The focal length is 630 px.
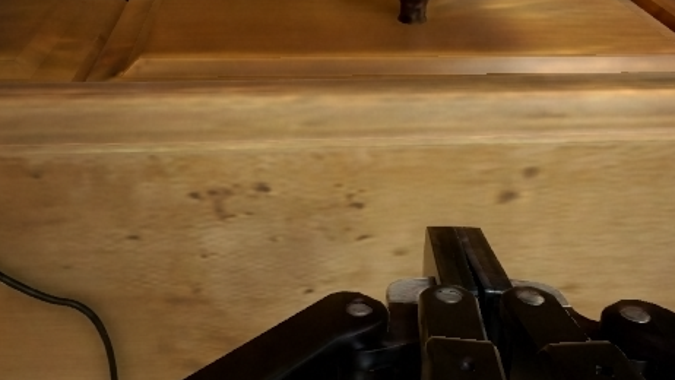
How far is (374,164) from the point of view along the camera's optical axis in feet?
0.697

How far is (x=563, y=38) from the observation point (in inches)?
10.49

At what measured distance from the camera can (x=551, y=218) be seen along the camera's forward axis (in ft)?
0.757

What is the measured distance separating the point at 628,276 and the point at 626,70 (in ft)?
0.266

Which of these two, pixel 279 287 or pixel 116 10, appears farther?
pixel 116 10

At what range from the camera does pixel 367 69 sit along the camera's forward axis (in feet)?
0.805

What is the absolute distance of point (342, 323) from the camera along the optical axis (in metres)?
0.114

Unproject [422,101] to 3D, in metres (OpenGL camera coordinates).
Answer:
(0.028, 0.029, -0.207)

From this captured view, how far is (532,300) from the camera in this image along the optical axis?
124 millimetres

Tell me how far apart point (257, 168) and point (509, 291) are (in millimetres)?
107

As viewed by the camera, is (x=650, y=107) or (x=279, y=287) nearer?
(x=650, y=107)

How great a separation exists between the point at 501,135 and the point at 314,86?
64 millimetres

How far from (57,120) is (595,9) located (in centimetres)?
23.8

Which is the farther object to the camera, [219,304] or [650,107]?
[219,304]

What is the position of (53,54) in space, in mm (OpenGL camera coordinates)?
(-116, 55, -257)

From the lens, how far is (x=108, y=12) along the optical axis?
0.302 meters

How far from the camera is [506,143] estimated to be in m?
0.212
